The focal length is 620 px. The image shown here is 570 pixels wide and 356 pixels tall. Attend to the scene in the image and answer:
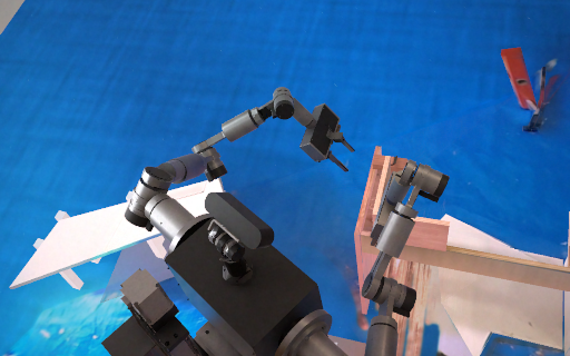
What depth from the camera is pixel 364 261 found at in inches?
83.69

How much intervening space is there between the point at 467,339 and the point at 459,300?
6.07 inches

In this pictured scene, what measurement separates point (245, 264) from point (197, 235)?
0.494 feet

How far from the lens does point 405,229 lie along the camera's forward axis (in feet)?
4.575

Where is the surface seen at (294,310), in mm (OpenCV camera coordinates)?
(19, 263, 1236)

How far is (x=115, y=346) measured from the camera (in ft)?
3.754

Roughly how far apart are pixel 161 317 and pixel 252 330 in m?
0.185

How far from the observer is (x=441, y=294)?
2355 mm

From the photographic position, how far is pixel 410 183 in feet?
4.723

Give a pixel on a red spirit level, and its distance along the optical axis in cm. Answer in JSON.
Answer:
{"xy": [512, 55], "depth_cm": 256.9}

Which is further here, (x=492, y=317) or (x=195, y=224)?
(x=492, y=317)

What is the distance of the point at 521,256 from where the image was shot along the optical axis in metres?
2.424

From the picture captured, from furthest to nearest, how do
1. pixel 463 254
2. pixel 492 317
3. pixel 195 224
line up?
pixel 492 317 → pixel 463 254 → pixel 195 224

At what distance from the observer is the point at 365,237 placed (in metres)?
1.927

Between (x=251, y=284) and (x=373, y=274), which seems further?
(x=373, y=274)

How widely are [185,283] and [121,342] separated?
0.684ft

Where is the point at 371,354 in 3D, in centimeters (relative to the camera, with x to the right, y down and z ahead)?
(17.9, 36.6, 129.6)

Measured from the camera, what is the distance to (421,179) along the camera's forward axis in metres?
1.382
